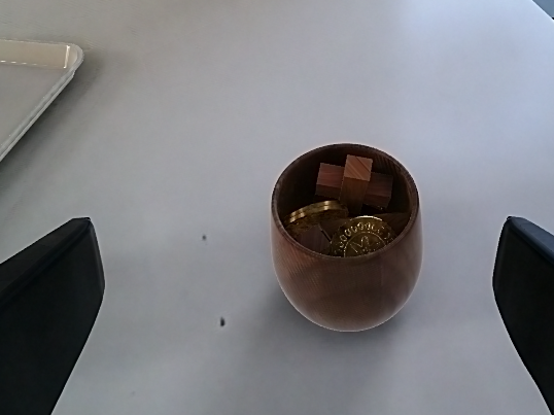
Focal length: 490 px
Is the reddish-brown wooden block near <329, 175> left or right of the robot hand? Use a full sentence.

The reddish-brown wooden block near <329, 175> lies to the gripper's right.

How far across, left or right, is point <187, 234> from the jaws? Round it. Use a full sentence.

The left/right displacement of point <187, 234> relative to the tool tip is 0.07 meters left.

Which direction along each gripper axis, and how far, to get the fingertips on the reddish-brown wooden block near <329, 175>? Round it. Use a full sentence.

The fingertips will meet the reddish-brown wooden block near <329, 175> after a gripper-frame move of 0.01 meters right, 0.03 meters down and 0.11 meters forward.

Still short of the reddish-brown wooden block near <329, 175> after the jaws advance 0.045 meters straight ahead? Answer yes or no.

Yes

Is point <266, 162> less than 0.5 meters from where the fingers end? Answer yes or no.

Yes

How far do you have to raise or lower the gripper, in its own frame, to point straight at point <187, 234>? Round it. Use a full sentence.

The gripper's vertical error to point <187, 234>, expressed in its own frame, is 0.10 meters down.

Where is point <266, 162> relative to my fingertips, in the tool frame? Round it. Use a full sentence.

In the tool frame, the offset from the fingertips to point <266, 162> is 0.02 meters left, 0.07 meters down and 0.21 meters forward.

